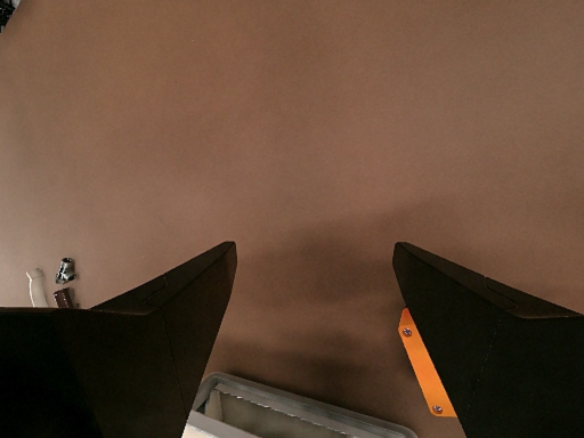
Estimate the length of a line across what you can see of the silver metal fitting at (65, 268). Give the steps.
True size ≈ 6.1 cm
Endpoints: (65, 257), (65, 284)
Apparent size = 284 - 257 = 27 px
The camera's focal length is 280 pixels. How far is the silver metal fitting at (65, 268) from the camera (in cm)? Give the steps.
Distance from the camera = focal length × true size / apparent size = 280 × 6.1 / 27 = 63.3 cm
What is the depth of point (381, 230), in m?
0.280
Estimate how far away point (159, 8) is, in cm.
36.3
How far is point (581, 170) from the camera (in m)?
0.204
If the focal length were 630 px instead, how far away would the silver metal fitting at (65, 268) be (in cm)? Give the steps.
Distance from the camera = focal length × true size / apparent size = 630 × 6.1 / 27 = 142.3 cm
